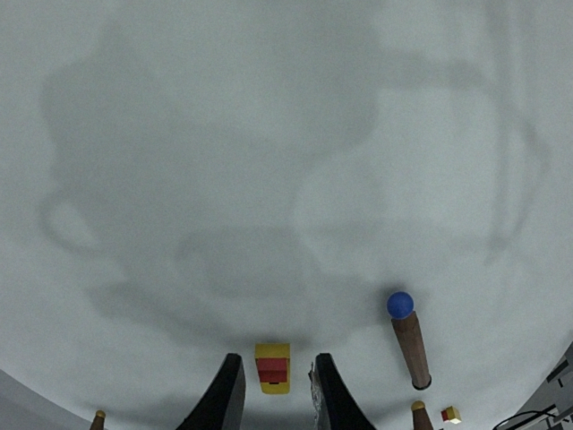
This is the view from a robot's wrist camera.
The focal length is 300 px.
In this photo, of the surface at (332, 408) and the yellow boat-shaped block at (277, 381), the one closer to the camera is the surface at (332, 408).
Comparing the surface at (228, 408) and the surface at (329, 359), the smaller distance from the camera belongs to the surface at (228, 408).
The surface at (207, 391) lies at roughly 8.9 cm from the camera.
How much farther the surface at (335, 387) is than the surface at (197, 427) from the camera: 2.0 cm.
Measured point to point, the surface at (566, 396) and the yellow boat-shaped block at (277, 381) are 50.1 cm apart.
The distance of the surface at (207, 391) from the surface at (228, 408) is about 1.0 cm.
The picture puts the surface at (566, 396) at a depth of 24.7 cm.
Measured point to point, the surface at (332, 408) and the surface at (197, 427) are 4.4 cm apart.
